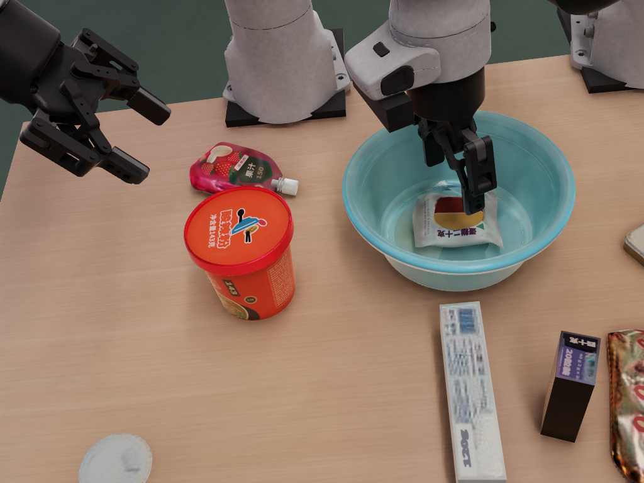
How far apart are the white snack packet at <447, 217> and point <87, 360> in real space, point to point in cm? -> roughly 43.1 centimetres
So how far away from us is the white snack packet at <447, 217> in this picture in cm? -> The camera is 80.0 centimetres from the white snack packet at <447, 217>.
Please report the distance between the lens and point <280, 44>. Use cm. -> Roughly 89.4 centimetres from the viewpoint.
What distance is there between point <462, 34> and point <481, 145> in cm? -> approx 10.7 centimetres
